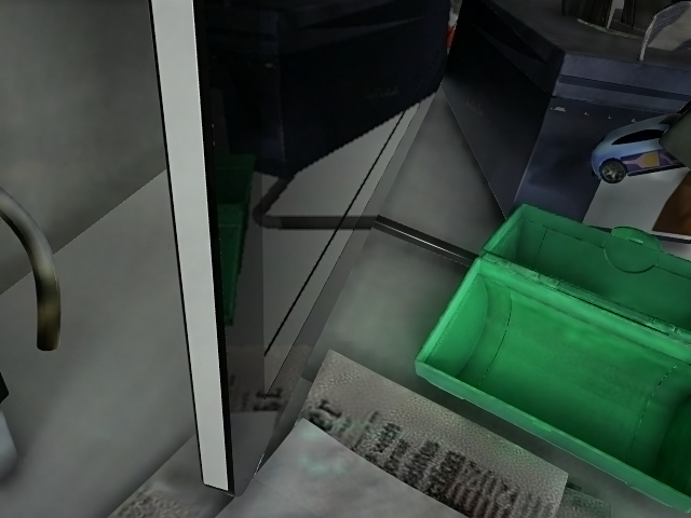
1. distance from camera to pixel (112, 235)? Reply in plain English.
It's roughly 41 centimeters from the lens.
2. From this vantage point, how far off is the green storage box @ (581, 385)? Reply in plain English.
Close to 32 centimeters.
3. Of pixel (62, 298) and pixel (411, 98), which lies nearer to the camera? Reply in plain English.
Pixel (62, 298) is closer to the camera.
4. Pixel (296, 404) is less than 50 centimeters from camera, true? Write 1 for yes and 0 for no.
1
5. How much distance separates the camera from pixel (607, 53)? Reply in plain English.
The depth is 41 centimeters.
6. Find the depth of pixel (50, 516). Reply in plain English.
24 centimeters from the camera.
7. Estimate how far from the lens pixel (309, 444) is. Reply in plain English.
Close to 25 centimeters.
